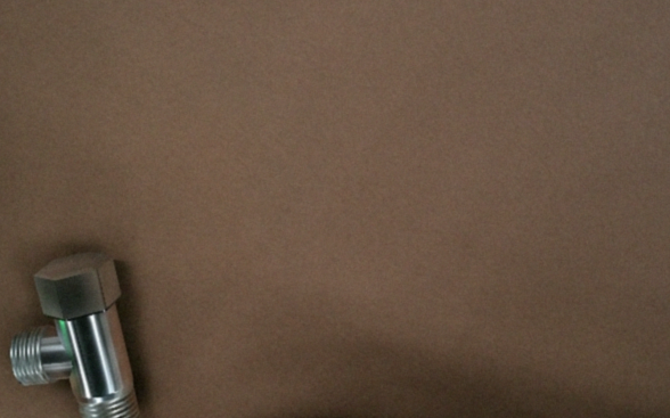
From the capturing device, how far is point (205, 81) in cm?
33.6

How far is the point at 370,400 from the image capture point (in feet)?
1.172

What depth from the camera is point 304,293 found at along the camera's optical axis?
350 millimetres

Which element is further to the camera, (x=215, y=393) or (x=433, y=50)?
(x=215, y=393)

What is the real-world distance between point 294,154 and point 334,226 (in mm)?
27

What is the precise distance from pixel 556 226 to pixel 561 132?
0.102ft

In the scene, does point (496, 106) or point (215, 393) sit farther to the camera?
point (215, 393)

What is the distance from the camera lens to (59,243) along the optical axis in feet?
1.143

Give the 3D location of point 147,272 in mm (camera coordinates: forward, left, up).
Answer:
(350, 64, -22)

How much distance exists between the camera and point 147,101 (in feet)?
1.108

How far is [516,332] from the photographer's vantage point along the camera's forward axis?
350mm

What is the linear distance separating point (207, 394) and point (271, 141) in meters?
0.092

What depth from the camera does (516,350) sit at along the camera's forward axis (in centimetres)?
35.2

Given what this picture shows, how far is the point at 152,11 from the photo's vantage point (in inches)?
13.05

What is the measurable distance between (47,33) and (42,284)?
3.18 inches

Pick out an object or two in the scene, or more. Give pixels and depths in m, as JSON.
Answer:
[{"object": "silver metal pipe fitting", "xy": [92, 316], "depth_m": 0.331}]

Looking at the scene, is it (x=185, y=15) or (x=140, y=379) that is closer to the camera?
(x=185, y=15)

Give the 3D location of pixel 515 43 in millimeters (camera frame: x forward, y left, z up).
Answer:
(330, -57, 52)
